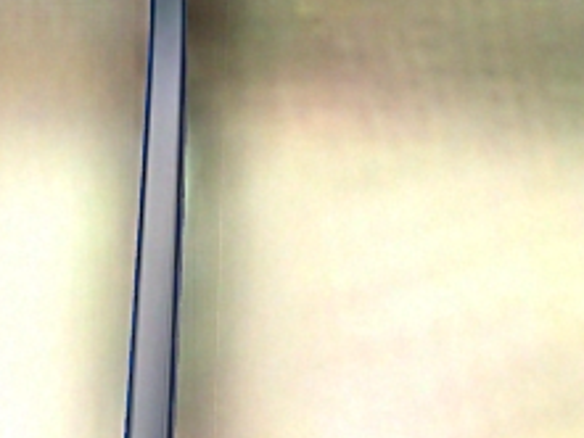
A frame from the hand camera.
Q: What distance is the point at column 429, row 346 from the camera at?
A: 18.0 cm
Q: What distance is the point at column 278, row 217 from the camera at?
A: 18.3 cm
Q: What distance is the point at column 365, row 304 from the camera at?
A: 18.1 cm
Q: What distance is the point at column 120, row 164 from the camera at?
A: 18.3 cm
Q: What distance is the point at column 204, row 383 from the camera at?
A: 17.6 cm
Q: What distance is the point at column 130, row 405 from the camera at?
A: 15.0 cm
